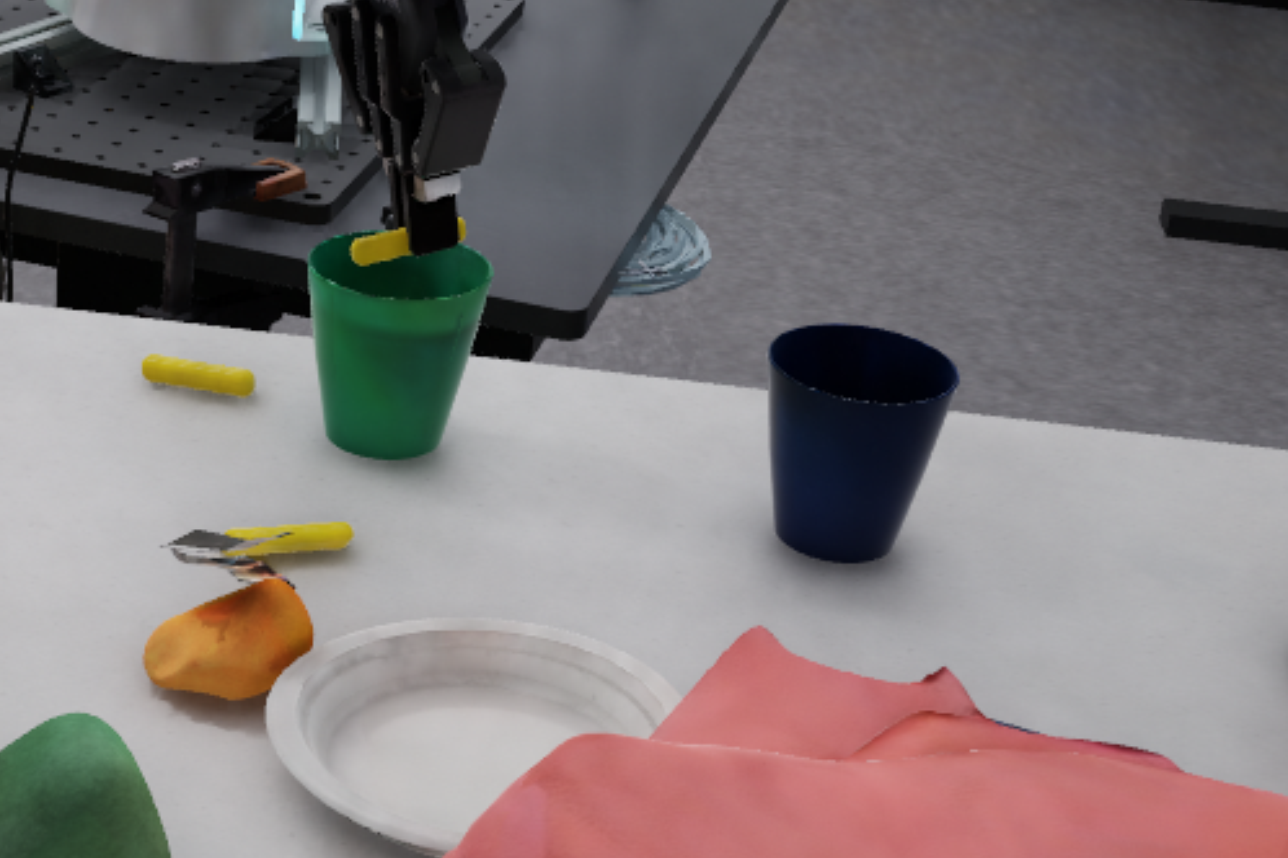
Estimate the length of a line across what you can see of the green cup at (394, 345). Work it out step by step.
Actual size ~ 6.8 cm
Edge pixels: (312, 345), (472, 345)
Size in the image = 472 - 312 = 160 px
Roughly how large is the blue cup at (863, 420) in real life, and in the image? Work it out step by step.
Actual size ~ 10.3 cm
Edge pixels: (863, 325), (863, 562)
Size in the image = 562 - 325 = 237 px
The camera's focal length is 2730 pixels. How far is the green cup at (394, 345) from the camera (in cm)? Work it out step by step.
Depth = focal length * actual size / size in the image = 2730 * 6.8 / 160 = 116.0 cm
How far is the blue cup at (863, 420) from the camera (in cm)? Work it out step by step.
Depth = focal length * actual size / size in the image = 2730 * 10.3 / 237 = 118.6 cm
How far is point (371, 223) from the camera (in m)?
1.555
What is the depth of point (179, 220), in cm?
148.7
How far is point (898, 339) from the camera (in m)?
1.161
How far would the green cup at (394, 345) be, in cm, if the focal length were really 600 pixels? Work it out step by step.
Depth = focal length * actual size / size in the image = 600 * 6.8 / 160 = 25.5 cm
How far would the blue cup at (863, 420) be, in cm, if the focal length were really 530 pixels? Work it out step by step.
Depth = focal length * actual size / size in the image = 530 * 10.3 / 237 = 23.0 cm
